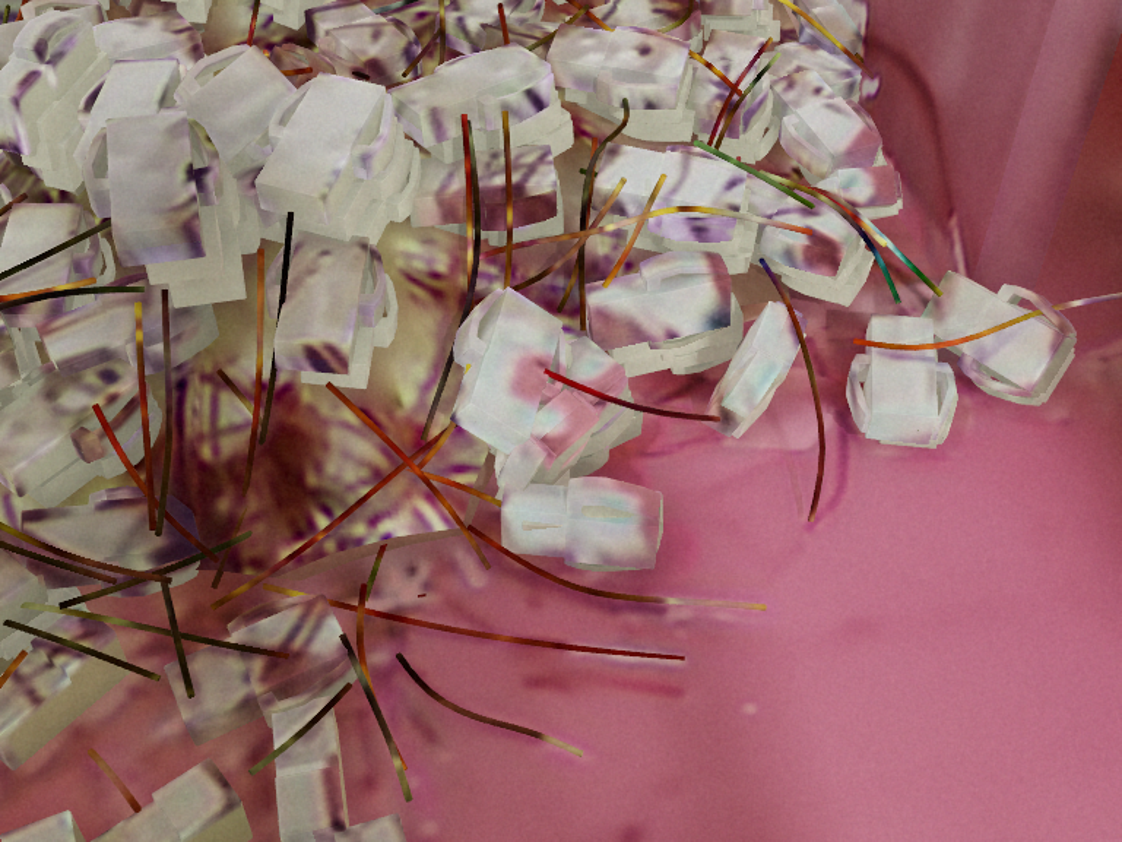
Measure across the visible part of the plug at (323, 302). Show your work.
True span ~ 1.7 cm
Endpoints: (286, 296), (382, 313)
Span in the image = sqrt((382 - 286)**2 + (313 - 296)**2) = 97 px
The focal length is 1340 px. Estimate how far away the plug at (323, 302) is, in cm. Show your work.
Depth = focal length * true span / span in the image = 1340 * 1.7 / 97 = 23.5 cm
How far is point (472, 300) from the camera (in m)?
0.255
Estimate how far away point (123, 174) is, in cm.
21.6
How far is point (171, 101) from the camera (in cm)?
25.4
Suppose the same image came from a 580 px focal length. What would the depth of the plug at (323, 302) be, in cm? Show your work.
Depth = focal length * true span / span in the image = 580 * 1.7 / 97 = 10.2 cm
